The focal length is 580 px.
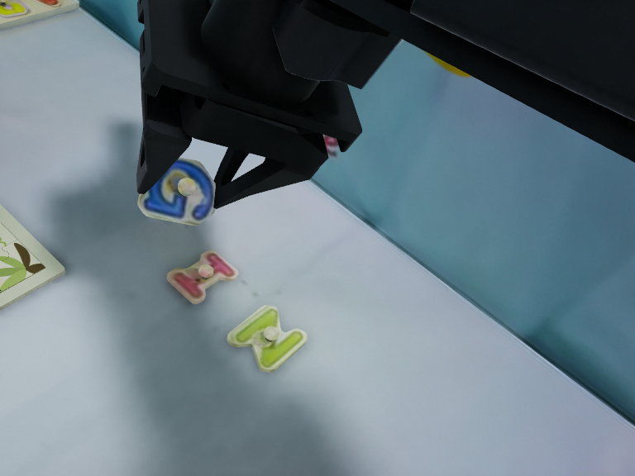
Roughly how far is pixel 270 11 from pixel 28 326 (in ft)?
0.811

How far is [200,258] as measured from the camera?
16.25 inches

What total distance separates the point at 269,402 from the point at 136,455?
0.273ft

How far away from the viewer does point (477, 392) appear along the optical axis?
16.02 inches

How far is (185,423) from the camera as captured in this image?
0.336 meters

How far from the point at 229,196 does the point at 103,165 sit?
0.180 m

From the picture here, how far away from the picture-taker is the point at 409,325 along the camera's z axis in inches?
16.91

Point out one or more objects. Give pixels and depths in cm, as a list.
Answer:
- dinosaur puzzle board (12, 293): 35.4 cm
- wooden alphabet peg board (35, 7): 54.4 cm

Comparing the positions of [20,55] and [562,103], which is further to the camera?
[20,55]

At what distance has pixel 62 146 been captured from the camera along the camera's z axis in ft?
1.473

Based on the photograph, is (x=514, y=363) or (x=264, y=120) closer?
(x=264, y=120)

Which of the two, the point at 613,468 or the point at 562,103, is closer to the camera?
the point at 562,103

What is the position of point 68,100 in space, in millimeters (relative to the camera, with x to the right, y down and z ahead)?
(-210, -116, 484)

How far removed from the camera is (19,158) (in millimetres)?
430

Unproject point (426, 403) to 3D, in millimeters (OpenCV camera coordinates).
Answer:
(74, 112, 390)

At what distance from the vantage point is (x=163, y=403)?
340 millimetres

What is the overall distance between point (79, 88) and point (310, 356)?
12.18 inches

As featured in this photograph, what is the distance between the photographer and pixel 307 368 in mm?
382
